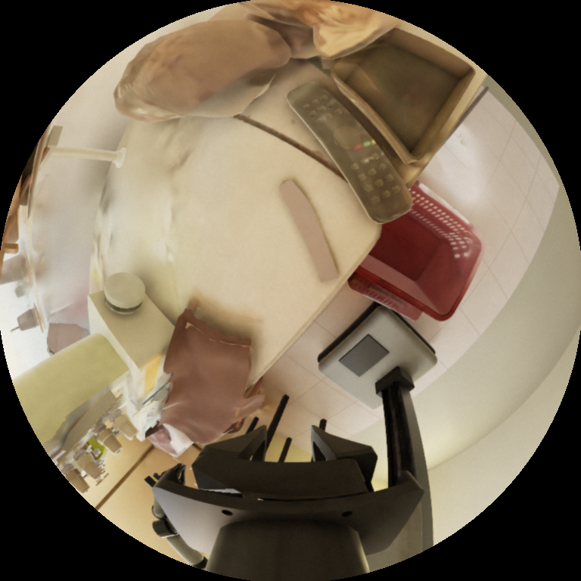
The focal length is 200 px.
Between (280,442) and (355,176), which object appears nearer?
(355,176)

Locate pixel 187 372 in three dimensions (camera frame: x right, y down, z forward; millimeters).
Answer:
(-169, 135, 285)

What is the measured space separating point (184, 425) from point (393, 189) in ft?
1.919

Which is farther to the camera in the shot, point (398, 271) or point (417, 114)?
point (398, 271)

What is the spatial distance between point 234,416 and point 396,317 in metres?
0.772

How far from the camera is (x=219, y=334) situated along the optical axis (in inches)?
9.40

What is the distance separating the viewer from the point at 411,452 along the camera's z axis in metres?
0.414

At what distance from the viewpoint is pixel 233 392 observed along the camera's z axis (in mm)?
263

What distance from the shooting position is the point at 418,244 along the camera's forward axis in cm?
83.7

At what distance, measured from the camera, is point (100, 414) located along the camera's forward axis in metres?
0.133

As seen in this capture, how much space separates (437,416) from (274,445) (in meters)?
1.372

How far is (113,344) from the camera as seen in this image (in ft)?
0.681

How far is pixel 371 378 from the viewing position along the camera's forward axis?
0.890 m

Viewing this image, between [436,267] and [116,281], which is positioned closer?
[116,281]

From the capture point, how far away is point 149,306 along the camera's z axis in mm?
281

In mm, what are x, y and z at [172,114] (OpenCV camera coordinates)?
(-163, -242, 167)

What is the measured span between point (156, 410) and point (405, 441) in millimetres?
734
